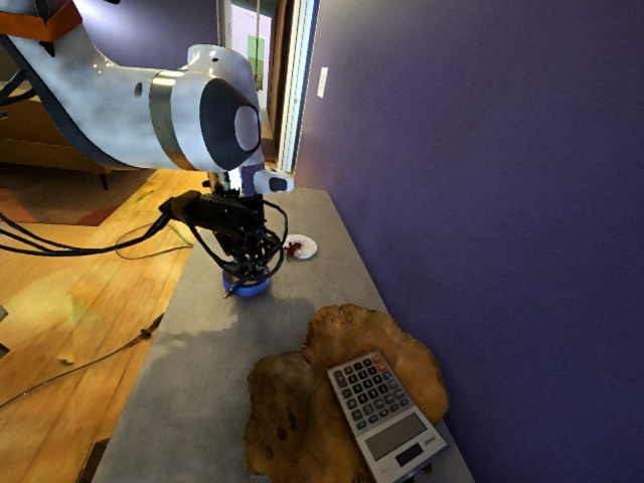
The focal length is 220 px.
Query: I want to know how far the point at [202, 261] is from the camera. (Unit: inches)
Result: 19.6
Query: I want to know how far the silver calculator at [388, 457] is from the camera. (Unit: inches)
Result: 9.9
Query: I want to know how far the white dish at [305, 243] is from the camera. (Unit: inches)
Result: 24.8
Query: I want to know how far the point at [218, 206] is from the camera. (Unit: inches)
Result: 11.5
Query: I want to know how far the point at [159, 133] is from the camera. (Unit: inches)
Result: 7.9
